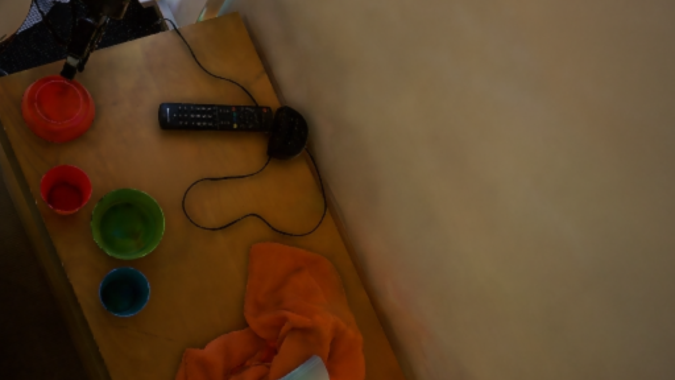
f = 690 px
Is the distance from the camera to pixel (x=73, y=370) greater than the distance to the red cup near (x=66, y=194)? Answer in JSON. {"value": true}
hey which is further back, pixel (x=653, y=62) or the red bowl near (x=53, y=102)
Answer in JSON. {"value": "red bowl near (x=53, y=102)"}
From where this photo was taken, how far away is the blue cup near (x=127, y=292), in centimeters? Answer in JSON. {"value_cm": 113.4}
